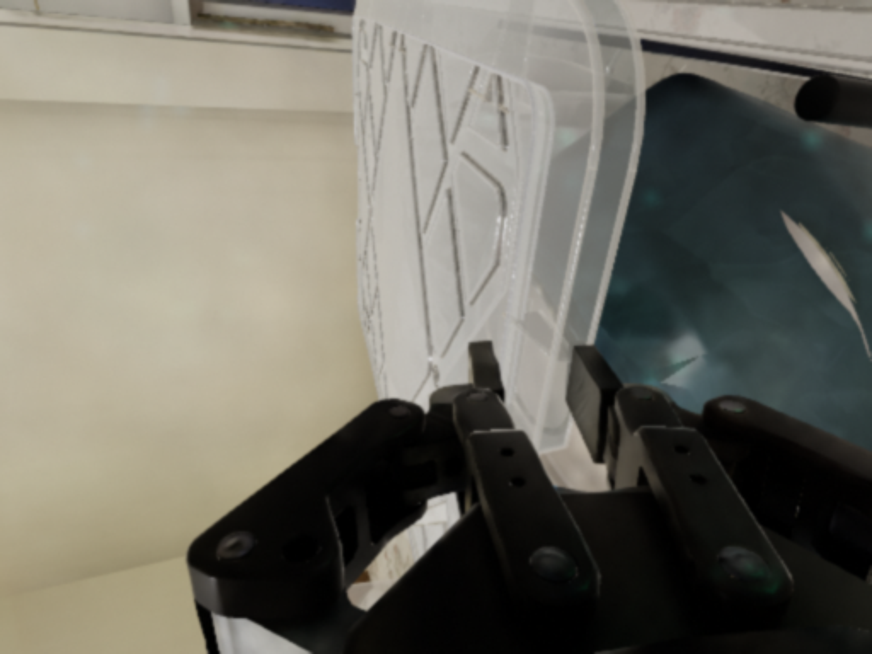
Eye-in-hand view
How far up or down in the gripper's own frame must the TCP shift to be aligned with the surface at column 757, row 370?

1.5 centimetres down

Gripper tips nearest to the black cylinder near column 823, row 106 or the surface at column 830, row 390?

the surface at column 830, row 390

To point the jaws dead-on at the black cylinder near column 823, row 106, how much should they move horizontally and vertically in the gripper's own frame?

17.5 centimetres right, then 8.8 centimetres up

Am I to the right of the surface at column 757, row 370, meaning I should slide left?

no

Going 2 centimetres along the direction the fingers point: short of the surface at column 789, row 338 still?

yes

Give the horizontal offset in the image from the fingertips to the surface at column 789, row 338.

11.3 centimetres right

